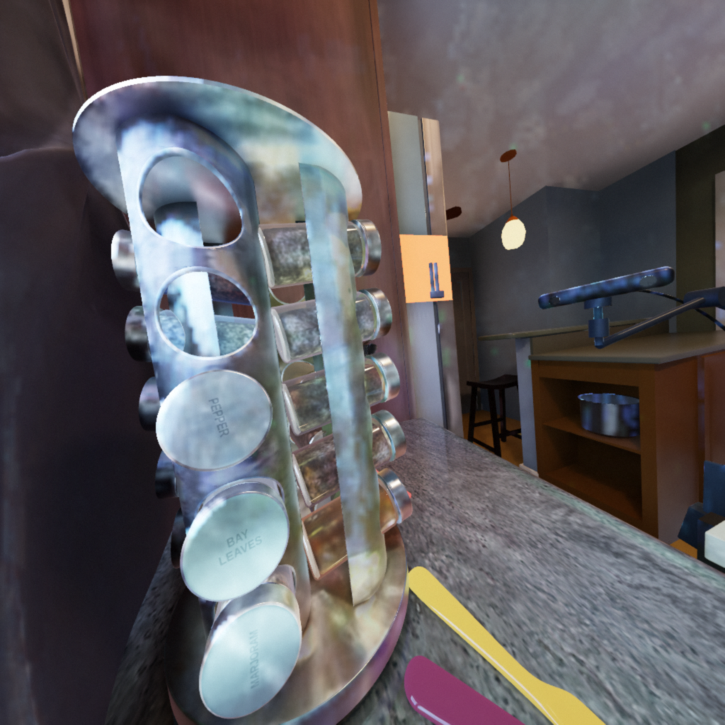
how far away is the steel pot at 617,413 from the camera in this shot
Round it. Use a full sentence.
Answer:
The camera sees the steel pot at 617,413 at a depth of 1.20 m.
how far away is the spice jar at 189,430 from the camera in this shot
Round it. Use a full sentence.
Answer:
The camera sees the spice jar at 189,430 at a depth of 0.10 m.
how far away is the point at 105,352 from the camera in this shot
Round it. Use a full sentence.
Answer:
The camera sees the point at 105,352 at a depth of 0.27 m.
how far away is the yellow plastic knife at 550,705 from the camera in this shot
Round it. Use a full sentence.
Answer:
The camera sees the yellow plastic knife at 550,705 at a depth of 0.12 m.
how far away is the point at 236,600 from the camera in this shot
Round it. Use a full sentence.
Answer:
The camera sees the point at 236,600 at a depth of 0.12 m.
